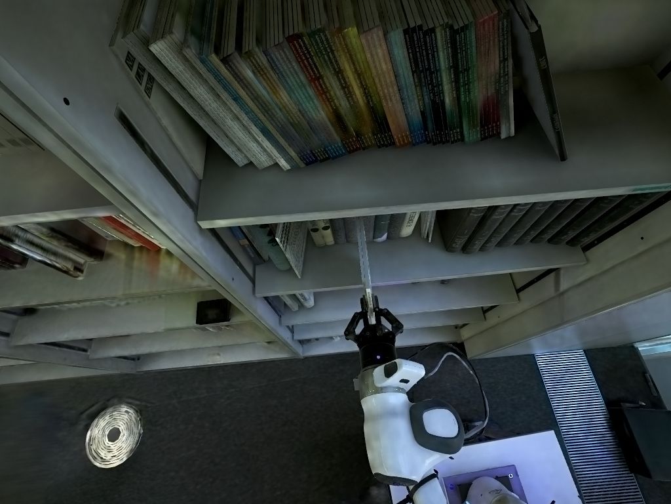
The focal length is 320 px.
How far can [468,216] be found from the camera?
751mm

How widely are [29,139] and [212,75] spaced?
1.101ft

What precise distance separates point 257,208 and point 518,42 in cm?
46.8

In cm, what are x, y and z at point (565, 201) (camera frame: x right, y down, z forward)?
(52.6, -11.6, 72.1)

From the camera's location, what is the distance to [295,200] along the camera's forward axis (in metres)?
0.557

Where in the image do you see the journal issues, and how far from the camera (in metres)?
(261, 66), 0.412 metres

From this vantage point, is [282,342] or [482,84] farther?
[282,342]

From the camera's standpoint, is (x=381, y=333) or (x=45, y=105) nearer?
(x=45, y=105)

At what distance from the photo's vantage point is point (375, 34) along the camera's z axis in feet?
1.336

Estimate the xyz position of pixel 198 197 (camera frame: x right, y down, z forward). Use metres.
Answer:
(-0.250, -0.100, 0.575)

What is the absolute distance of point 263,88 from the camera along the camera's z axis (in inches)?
17.18

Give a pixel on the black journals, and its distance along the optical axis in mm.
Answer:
[426,22], 413 mm

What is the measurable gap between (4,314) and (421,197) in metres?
1.553

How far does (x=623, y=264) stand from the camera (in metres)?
0.830

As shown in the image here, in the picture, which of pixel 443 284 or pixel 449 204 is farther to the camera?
pixel 443 284

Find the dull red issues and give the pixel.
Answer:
(489,21)

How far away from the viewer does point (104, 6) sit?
0.361 m

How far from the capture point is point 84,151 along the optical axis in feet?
1.071

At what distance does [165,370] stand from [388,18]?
84.67 inches

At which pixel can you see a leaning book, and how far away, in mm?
(532, 72), 451 mm

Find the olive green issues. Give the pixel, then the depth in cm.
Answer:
(333,67), 44.7 cm

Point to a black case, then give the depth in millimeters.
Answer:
(653, 428), 1633 millimeters

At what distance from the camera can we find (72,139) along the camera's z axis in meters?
0.311
